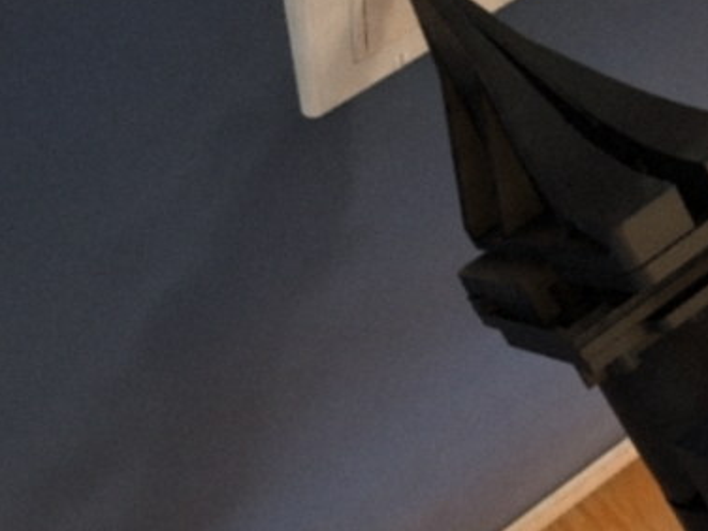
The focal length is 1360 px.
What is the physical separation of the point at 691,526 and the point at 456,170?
4.76 inches

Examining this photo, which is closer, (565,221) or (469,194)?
(565,221)

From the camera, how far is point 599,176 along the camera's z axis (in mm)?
330

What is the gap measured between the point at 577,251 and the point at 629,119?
3.9 centimetres

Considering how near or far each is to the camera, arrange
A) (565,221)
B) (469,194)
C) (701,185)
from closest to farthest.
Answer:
1. (701,185)
2. (565,221)
3. (469,194)

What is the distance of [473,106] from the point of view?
0.392 m

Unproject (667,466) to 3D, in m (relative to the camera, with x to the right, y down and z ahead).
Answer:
(0.084, 0.054, 0.360)

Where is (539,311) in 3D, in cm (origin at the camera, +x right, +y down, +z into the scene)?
(4.9, 1.2, 35.7)

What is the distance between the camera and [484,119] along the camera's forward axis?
377 millimetres

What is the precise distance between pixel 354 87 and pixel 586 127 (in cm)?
11.3

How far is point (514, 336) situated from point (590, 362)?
0.208ft

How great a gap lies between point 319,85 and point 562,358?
0.132 metres

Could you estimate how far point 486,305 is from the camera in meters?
0.390

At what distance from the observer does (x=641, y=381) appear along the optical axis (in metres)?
0.349

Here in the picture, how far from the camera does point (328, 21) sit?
404 millimetres

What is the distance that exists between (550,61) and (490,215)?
0.059m

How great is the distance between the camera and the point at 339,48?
0.420 meters

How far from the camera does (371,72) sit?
44.5 cm

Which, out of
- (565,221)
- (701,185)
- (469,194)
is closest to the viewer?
(701,185)

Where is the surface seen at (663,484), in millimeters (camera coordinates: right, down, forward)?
(85, 60, 368)

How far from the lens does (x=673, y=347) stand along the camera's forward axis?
13.41 inches

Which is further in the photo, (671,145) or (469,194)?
(469,194)
